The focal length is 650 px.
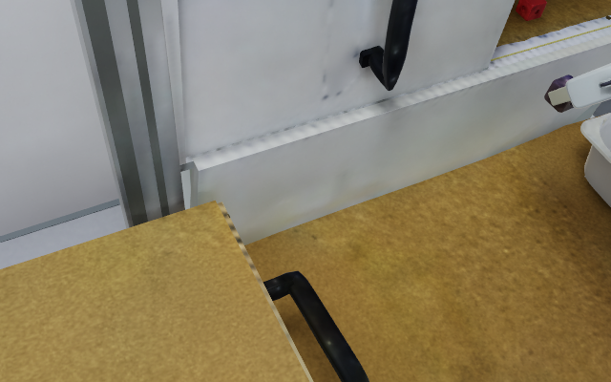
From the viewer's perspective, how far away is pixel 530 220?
115.5cm

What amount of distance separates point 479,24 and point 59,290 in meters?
0.664

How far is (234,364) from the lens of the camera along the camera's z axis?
716mm

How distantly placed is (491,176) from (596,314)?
0.304 metres

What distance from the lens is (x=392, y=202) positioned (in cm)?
115.3

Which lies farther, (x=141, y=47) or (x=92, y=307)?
(x=92, y=307)

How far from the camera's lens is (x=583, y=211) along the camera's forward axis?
3.862 ft

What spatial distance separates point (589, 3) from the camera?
1.172m

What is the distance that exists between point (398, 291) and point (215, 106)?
0.440m

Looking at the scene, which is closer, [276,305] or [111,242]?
[111,242]

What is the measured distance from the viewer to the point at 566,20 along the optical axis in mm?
1132

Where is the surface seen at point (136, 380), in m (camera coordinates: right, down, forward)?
(-0.179, 0.202, 0.696)

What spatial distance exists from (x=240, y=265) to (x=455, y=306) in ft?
1.350

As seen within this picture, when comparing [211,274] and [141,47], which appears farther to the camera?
[211,274]

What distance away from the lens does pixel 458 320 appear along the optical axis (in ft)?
3.353

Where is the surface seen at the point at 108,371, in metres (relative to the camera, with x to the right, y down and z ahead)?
(-0.211, 0.193, 0.698)

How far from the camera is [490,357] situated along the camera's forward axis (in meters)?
0.988
